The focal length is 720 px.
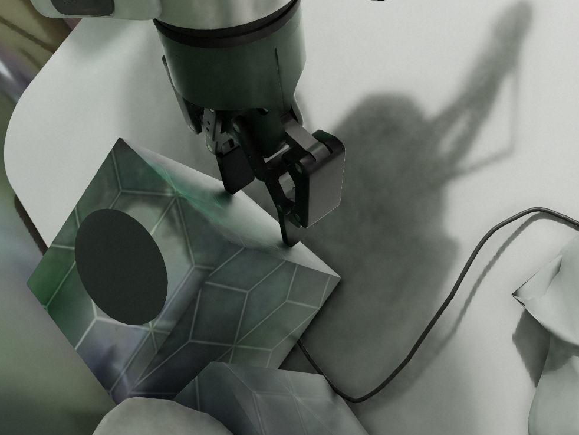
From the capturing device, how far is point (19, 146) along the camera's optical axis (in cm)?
68.7

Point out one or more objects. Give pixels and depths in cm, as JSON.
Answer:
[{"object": "keyboard cable", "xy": [423, 336], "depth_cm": 43.2}]

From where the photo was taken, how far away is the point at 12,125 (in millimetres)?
699

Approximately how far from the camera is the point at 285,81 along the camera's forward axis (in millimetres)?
366

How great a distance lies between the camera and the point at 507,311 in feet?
1.41

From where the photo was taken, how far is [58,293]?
0.43 meters

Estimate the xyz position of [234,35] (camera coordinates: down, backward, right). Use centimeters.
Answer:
(-8.4, -33.2, -2.6)

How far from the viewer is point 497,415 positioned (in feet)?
1.37

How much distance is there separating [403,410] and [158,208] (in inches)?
7.68

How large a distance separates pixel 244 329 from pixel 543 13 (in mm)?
280

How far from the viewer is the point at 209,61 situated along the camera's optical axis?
0.34 m

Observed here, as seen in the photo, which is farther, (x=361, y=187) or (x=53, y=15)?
(x=361, y=187)

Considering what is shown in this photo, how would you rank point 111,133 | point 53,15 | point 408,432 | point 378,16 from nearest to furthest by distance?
point 53,15, point 408,432, point 378,16, point 111,133

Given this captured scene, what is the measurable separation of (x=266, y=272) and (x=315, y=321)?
91 millimetres

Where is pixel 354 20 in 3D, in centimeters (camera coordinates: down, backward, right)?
(-14.7, -53.7, 4.8)

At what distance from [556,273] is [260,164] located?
6.98 inches

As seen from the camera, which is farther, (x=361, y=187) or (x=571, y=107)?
(x=361, y=187)

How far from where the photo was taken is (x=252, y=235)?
421 millimetres
